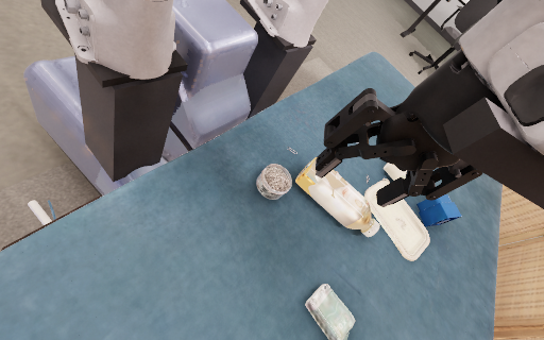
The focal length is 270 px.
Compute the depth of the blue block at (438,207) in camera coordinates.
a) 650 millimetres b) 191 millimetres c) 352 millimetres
a) 650 millimetres
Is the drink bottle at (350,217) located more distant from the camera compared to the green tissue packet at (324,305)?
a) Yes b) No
a) Yes
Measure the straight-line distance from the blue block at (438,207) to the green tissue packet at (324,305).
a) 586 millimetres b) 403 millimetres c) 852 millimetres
b) 403 millimetres
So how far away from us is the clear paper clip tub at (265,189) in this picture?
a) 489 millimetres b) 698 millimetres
a) 489 millimetres
